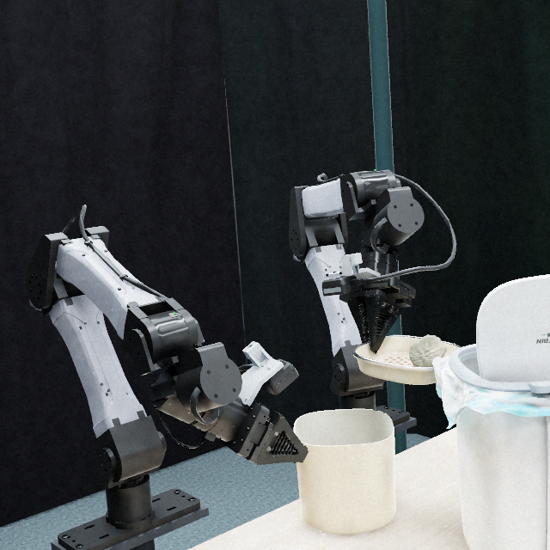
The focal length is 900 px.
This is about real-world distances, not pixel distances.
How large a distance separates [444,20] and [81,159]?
3.975ft

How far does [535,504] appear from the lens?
3.407 ft

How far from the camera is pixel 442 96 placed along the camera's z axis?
2863mm

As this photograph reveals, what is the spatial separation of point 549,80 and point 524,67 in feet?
0.272

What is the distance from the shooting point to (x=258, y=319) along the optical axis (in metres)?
3.253

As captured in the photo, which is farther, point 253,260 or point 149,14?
point 253,260

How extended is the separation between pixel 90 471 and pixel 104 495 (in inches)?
3.68

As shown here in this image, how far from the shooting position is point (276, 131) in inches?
122.88

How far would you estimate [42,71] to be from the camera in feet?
8.740

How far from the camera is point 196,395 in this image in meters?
1.013

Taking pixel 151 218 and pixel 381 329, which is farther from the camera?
pixel 151 218

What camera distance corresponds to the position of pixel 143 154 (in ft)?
9.565

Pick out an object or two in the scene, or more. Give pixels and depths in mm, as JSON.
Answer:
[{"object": "beige container", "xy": [334, 442], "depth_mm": 1331}, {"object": "bin liner", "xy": [516, 401], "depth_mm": 993}]

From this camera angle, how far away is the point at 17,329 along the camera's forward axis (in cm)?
274.4

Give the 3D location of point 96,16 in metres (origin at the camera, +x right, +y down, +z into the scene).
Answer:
(-0.552, -0.800, 2.783)

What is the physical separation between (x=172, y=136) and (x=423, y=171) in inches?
33.10

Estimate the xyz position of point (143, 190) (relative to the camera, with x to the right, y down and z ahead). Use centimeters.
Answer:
(-42.8, -27.7, 293.6)

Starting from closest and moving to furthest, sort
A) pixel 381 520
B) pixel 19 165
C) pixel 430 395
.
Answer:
pixel 381 520 → pixel 19 165 → pixel 430 395
